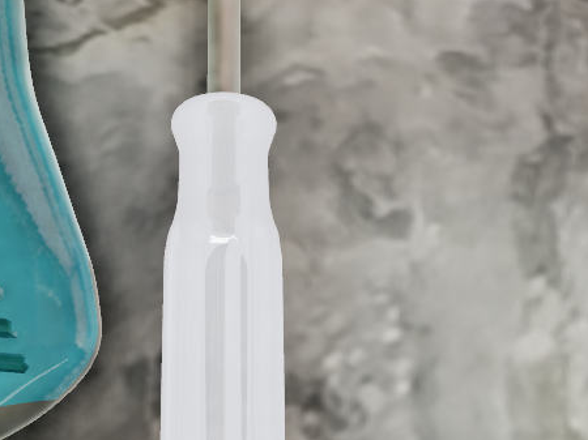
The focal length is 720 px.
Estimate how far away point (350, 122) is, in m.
0.11
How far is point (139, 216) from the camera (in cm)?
10.5
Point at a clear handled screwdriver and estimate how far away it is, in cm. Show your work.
Position in the image: (203, 276)
Edges: (165, 248), (280, 248)
Apparent size = 280 - 165 = 115 px
True size ≈ 1.5 cm
Depth = focal length * true size / apparent size = 720 * 1.5 / 115 = 9.4 cm
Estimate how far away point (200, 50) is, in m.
0.11
